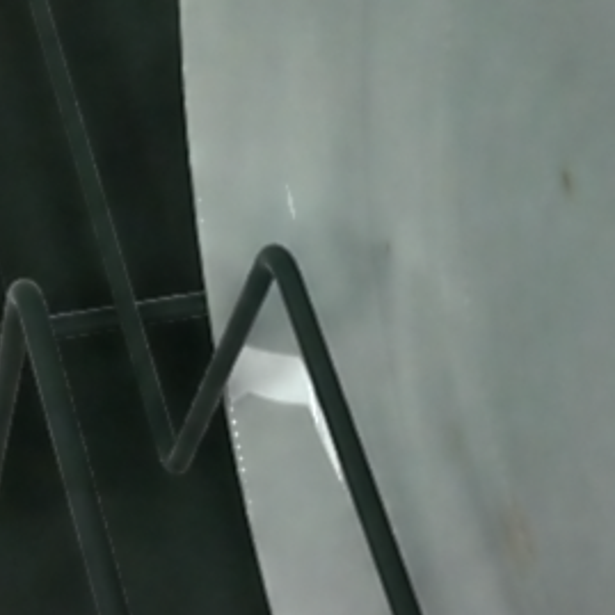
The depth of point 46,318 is 184 mm.
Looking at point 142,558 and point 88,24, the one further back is point 88,24.
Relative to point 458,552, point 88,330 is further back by 50 mm.
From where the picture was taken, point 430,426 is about 221 mm away.
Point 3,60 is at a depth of 315 mm.
